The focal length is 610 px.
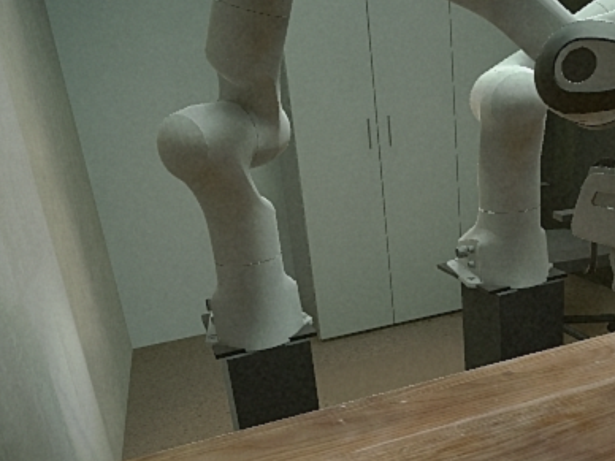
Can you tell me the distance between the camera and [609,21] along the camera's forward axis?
1.891 feet

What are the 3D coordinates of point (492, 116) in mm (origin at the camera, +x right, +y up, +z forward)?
(302, 184, 994)

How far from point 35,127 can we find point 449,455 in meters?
1.888

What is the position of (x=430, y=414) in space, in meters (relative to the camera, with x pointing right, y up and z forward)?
(0.151, -0.226, 0.720)

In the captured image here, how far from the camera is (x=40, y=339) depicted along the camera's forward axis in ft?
5.071

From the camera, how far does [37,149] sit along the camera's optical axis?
6.677 feet

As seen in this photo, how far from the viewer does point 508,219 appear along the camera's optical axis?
1.081 metres

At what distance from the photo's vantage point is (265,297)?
0.972 meters

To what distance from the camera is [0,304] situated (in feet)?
4.283

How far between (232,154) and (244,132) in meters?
0.045

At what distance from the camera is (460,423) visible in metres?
0.692

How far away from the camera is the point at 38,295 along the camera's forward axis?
1.631 meters

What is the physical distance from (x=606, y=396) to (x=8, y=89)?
1768 mm

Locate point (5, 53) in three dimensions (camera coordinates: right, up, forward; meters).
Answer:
(-0.894, 0.521, 1.901)

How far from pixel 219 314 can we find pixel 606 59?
66.9cm

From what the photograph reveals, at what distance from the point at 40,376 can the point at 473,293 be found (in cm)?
104.1

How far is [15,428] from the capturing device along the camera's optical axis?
3.970 ft
